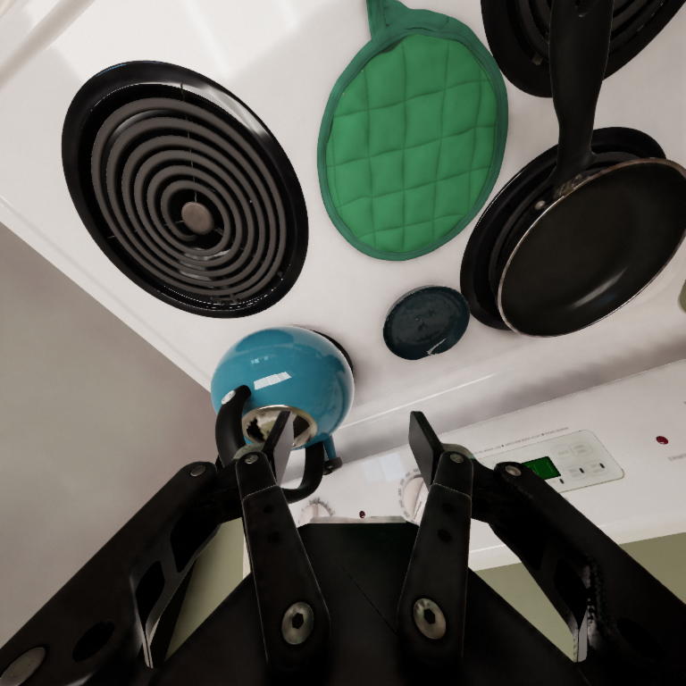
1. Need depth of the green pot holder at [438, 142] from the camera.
23.6 cm.
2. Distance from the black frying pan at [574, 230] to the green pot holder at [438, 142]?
Close to 20.4 cm.
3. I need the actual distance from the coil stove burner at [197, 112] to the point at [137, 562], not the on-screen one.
It comes to 31.2 cm.
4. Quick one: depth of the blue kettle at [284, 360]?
Estimated at 27.6 cm.
